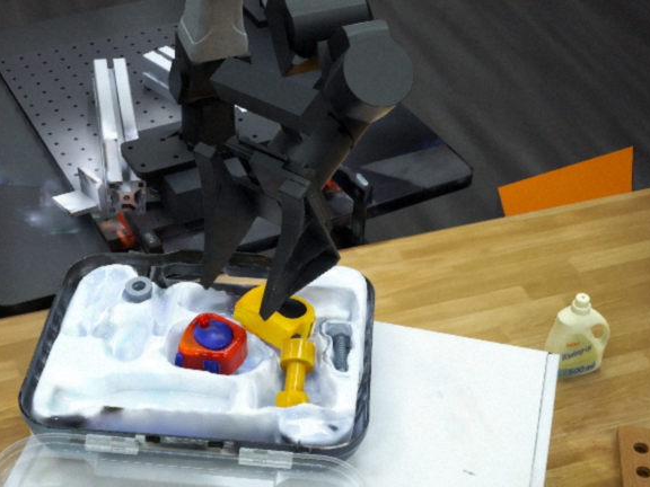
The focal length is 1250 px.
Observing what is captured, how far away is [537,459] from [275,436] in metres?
0.216

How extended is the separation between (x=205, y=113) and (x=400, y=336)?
40.2 centimetres

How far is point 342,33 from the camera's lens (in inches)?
37.61

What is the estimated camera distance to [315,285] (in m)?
1.111

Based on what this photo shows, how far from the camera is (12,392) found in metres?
1.229

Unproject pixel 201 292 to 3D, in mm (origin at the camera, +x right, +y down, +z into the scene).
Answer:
(-111, 44, 1123)

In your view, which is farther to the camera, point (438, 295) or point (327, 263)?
point (438, 295)

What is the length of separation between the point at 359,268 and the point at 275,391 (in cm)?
37.5

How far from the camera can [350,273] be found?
1119 millimetres

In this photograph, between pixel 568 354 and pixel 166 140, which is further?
pixel 166 140

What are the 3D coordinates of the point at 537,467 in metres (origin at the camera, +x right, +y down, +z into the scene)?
(0.173, 0.182, 1.021)

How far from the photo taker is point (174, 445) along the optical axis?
96.9 cm

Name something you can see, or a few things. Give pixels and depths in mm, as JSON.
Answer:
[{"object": "grey toy screw", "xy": [336, 334], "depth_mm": 1059}, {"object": "pale yellow bottle", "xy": [583, 347], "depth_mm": 1244}, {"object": "yellow toy bolt", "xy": [293, 393], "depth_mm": 1023}]

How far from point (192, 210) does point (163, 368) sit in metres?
0.414

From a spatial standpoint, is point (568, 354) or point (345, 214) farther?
point (345, 214)

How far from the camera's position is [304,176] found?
952mm

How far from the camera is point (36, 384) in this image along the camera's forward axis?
1039 mm

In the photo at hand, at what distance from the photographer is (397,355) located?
3.689ft
